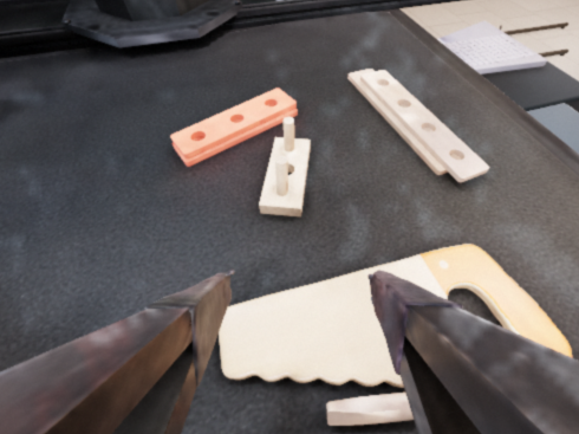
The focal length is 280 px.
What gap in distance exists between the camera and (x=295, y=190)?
0.199m

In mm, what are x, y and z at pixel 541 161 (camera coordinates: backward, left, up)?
(-218, -208, 46)

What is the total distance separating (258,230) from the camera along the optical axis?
19.6 cm

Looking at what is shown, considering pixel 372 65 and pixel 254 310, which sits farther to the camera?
pixel 372 65

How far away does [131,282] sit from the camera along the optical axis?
0.180 m

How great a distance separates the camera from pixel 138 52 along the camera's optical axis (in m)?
0.334

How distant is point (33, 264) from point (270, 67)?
0.871ft

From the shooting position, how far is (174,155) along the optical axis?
238 millimetres

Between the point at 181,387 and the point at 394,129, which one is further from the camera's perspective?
the point at 394,129

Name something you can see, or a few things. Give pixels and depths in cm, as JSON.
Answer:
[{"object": "small block", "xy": [291, 199], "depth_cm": 19.5}, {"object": "wooden block", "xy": [463, 172], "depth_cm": 20.1}, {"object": "perforated block", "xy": [220, 123], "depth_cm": 24.1}]

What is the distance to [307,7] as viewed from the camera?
0.362 metres

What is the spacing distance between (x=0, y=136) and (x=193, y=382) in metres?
0.307

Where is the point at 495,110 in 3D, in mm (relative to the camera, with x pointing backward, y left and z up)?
(-255, -198, 102)

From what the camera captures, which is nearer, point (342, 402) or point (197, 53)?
point (342, 402)

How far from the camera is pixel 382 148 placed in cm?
23.3

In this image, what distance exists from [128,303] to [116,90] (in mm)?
229

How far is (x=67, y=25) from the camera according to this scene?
0.325 metres

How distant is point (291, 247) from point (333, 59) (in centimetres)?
24.2
